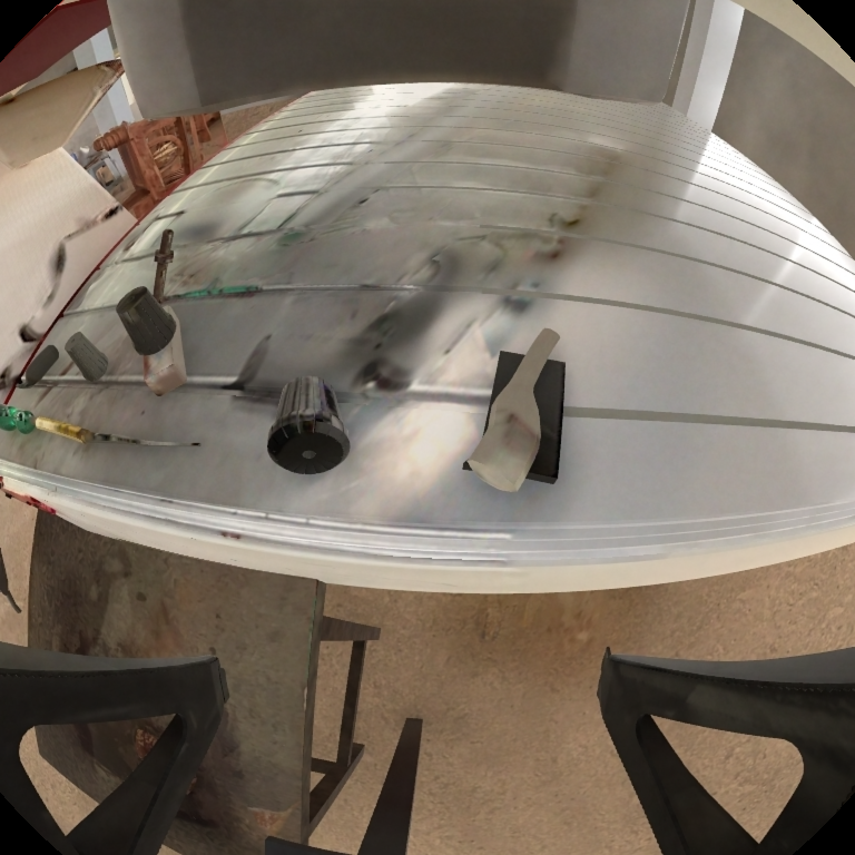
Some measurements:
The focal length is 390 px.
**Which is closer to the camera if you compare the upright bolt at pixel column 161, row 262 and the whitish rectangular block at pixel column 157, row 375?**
The whitish rectangular block.

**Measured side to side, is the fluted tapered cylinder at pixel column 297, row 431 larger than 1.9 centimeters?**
Yep.

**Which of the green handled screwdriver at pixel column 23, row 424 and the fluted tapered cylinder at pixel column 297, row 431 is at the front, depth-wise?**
The fluted tapered cylinder.

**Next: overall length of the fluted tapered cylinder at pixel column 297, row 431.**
6.2 centimeters.

